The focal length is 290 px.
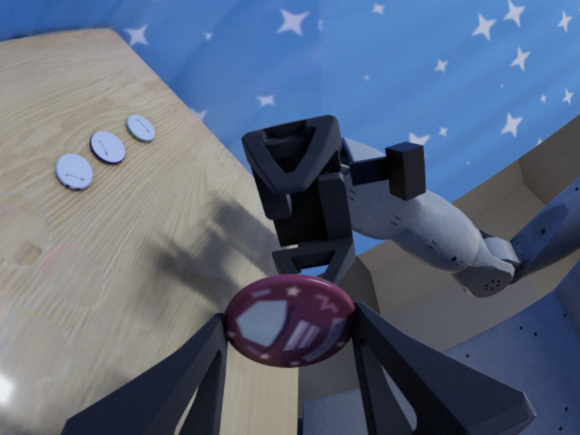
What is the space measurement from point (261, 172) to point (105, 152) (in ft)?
0.76

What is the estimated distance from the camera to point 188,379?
0.06 m

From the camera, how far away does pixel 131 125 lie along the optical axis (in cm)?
33.2

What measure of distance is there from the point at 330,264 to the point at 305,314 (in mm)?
103

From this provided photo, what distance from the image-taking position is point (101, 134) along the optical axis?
0.28 meters

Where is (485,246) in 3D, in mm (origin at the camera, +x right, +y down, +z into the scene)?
(332, 48, 406)

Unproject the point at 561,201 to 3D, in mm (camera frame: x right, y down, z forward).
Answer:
(505, -32, 361)

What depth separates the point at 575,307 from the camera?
199mm

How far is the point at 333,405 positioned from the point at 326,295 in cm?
34.4

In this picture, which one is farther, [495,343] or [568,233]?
[568,233]

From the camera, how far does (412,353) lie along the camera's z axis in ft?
0.21

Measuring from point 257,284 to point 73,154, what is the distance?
268 mm

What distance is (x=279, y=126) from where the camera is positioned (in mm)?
188

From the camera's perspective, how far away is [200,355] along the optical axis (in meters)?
0.07

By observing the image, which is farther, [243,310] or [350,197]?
[350,197]

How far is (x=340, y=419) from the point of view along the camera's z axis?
316 millimetres

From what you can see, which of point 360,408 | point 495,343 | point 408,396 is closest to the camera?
point 408,396
